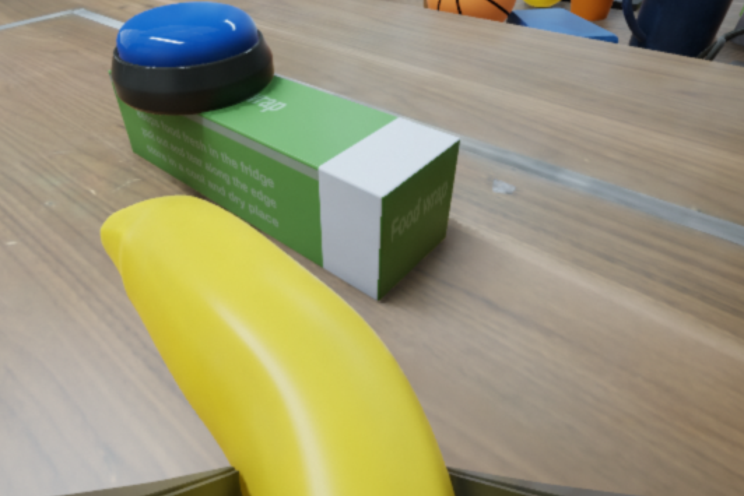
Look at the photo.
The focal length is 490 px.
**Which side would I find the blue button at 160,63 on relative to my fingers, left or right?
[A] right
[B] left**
[B] left

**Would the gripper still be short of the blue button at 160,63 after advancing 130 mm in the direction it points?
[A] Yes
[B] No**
[A] Yes

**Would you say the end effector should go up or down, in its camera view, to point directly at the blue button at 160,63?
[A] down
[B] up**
[B] up

